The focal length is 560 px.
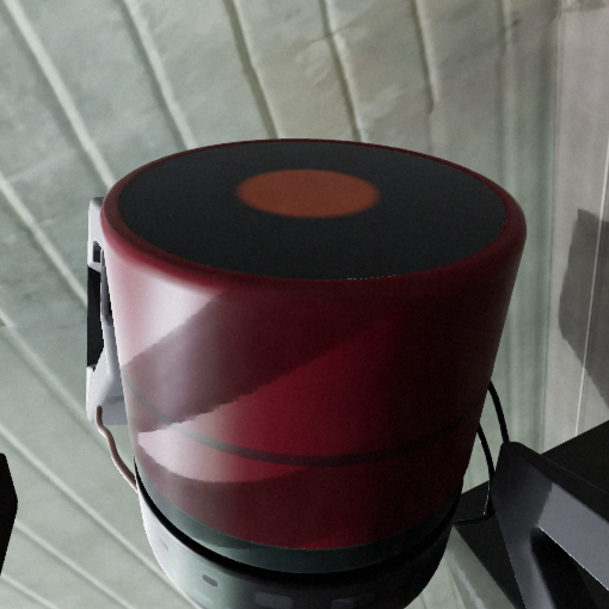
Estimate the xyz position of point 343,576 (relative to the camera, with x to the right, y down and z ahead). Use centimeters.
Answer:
(0.5, 4.2, 9.1)

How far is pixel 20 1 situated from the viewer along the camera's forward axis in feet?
0.99

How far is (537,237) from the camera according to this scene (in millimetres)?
597

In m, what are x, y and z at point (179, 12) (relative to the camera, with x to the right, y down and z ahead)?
(-0.079, -0.184, 0.339)

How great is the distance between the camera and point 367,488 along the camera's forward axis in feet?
0.27

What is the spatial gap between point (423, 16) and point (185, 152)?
0.36 meters

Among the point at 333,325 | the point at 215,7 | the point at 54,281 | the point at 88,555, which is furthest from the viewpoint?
the point at 88,555

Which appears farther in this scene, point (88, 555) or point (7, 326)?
point (88, 555)

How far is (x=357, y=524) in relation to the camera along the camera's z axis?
0.08 meters

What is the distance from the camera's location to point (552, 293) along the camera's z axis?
0.66 metres

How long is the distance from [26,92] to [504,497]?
1.146 ft

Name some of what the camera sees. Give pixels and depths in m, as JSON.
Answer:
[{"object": "red cylinder", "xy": [330, 259], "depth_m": 0.070}]

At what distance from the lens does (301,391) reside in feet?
0.23

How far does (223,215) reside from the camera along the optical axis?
3.18 inches

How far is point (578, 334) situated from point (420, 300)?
25.67 inches

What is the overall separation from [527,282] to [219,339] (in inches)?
24.46

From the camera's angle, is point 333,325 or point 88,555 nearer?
point 333,325

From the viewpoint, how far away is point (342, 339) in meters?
0.07
